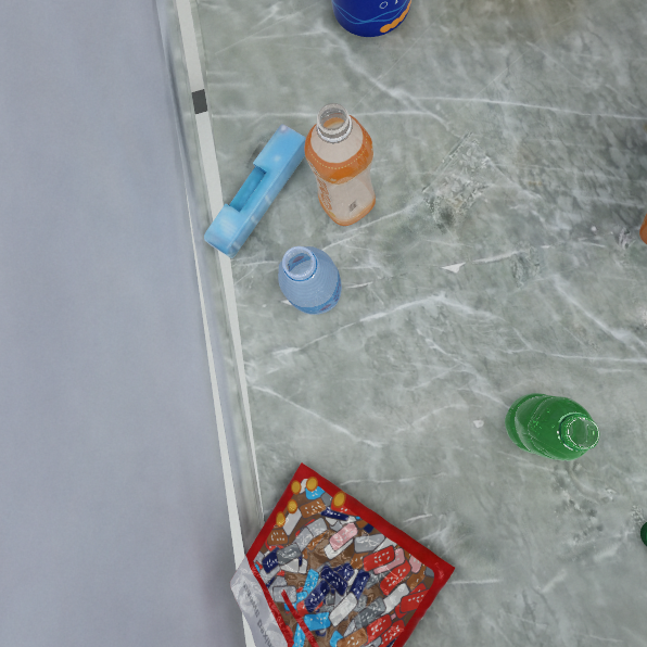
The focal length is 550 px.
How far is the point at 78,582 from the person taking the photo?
0.375 meters

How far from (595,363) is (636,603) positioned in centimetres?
24.1

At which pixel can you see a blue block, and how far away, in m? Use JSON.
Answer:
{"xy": [229, 219], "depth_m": 0.653}

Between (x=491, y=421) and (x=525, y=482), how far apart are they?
0.071 m

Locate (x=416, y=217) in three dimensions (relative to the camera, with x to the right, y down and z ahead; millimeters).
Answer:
(111, -128, 666)

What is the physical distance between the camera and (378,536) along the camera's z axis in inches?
23.70

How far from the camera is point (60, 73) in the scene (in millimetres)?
459

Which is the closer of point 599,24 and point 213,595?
point 213,595

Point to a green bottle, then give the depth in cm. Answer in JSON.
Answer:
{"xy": [534, 430], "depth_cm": 51.8}

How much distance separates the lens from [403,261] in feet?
2.169

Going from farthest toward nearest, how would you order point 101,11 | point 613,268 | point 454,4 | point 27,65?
point 454,4, point 613,268, point 101,11, point 27,65

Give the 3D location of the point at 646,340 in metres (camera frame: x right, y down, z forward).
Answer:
(0.350, 0.017, 0.625)

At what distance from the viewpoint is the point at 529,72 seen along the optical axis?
26.50 inches

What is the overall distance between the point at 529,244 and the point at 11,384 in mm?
547

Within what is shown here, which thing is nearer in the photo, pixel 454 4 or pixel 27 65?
pixel 27 65

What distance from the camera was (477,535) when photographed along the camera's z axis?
0.619 m

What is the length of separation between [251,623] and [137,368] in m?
0.293

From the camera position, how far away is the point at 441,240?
2.164 feet

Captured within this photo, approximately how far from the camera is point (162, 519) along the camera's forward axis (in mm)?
521

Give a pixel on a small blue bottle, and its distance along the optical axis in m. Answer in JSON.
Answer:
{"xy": [306, 280], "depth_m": 0.529}
